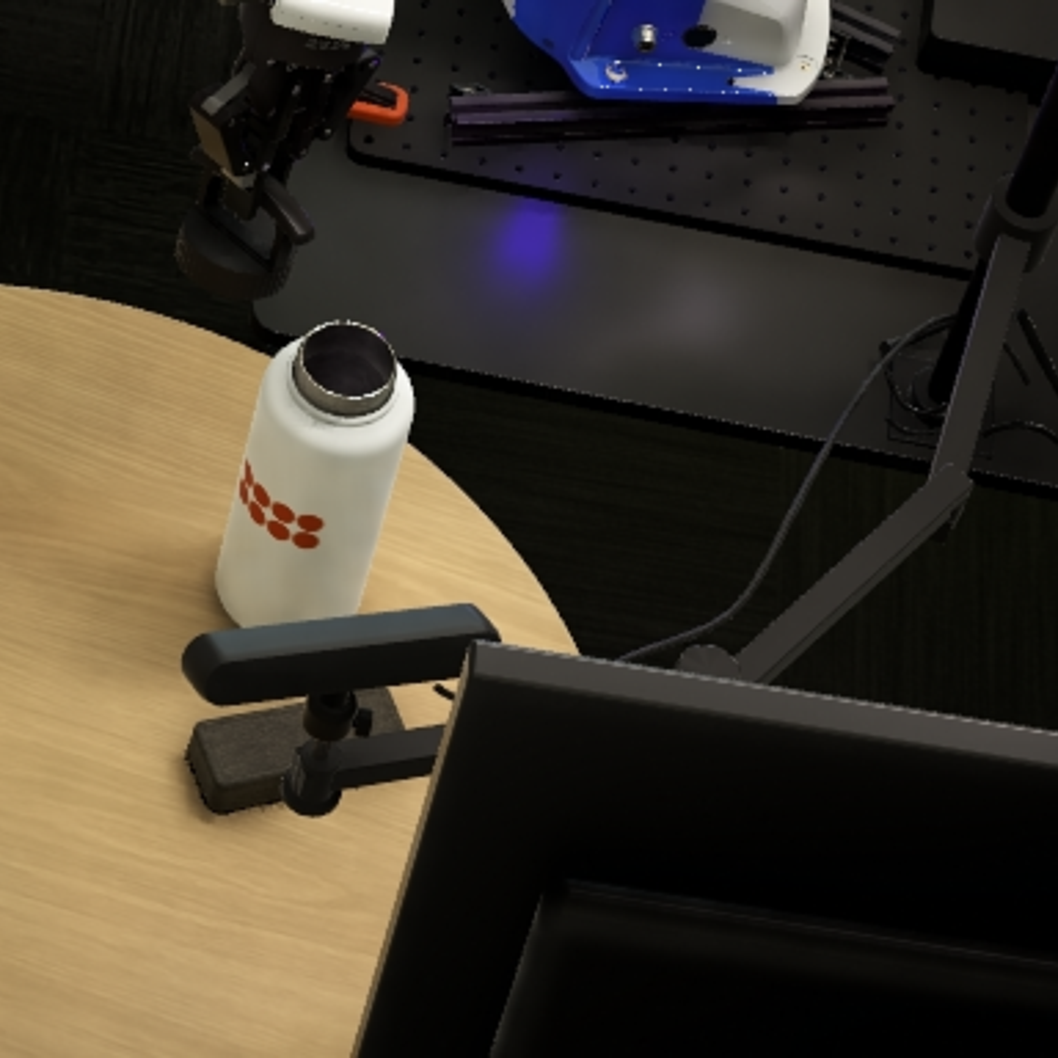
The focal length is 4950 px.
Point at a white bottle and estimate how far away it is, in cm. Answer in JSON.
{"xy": [332, 519], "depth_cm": 291.6}
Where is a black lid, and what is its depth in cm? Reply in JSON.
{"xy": [219, 249], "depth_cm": 285.3}
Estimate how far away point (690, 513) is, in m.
4.024
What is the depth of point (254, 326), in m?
3.163
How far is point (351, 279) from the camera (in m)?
3.190
